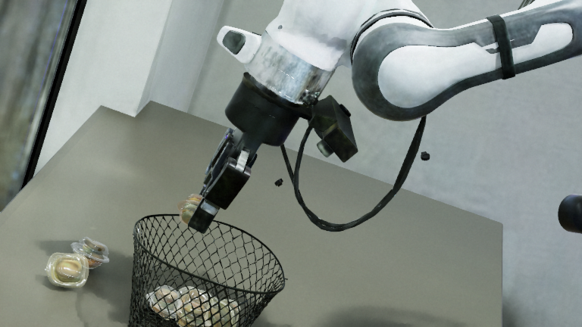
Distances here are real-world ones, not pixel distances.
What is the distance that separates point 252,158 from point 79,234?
0.359 m

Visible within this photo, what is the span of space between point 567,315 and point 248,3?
84.7cm

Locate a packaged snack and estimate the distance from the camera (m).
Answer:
(72, 270), 2.048 m

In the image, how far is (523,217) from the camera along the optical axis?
3449mm

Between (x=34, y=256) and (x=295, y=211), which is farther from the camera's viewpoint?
(x=295, y=211)

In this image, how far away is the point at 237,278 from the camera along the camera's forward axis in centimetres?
226.7

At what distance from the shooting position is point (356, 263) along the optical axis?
2463mm

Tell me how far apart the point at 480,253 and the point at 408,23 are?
867 millimetres

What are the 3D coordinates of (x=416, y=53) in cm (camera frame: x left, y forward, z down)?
(-12.7, 185.1, -11.2)

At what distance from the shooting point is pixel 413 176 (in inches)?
136.11

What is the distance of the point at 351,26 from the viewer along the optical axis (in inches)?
76.11

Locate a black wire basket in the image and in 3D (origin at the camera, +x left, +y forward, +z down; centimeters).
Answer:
[132, 300], at (17.3, 200.2, 15.0)

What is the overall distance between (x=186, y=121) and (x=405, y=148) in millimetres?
722

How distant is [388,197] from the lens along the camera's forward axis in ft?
6.751

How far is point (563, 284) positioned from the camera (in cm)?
347.2

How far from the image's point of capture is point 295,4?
1.930 metres

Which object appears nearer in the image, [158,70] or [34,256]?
[34,256]

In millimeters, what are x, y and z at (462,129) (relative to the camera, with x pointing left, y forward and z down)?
(-321, 3421, -64)

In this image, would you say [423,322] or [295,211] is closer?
[423,322]
